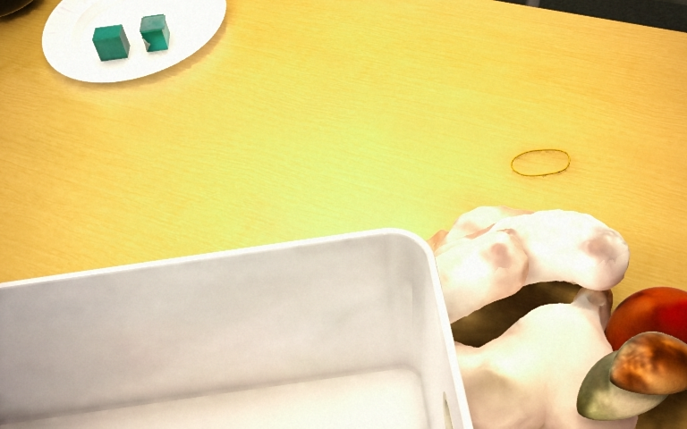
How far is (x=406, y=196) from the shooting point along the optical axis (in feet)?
2.414

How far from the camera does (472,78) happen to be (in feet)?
2.748

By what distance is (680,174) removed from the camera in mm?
716

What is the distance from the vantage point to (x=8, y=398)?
593mm

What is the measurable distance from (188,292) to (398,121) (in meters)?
0.358

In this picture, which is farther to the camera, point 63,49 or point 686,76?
point 63,49

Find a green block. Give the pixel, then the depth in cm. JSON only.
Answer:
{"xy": [105, 42], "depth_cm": 90.6}

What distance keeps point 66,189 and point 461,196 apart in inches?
15.60

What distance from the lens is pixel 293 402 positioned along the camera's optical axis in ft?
1.978

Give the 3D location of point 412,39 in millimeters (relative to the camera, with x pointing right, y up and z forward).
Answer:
(79, 200, 893)

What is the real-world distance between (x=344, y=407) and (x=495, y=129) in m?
0.335

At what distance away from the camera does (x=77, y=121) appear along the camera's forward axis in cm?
86.3

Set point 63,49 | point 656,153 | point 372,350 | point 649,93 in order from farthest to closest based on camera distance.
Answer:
point 63,49 → point 649,93 → point 656,153 → point 372,350

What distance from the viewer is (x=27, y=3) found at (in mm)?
1013

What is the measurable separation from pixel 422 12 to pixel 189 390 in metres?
0.537

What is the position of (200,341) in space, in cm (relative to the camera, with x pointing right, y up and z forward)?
(-10.3, -9.2, 56.3)

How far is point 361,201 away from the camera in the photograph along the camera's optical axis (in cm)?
73.7

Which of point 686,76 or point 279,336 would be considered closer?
point 279,336
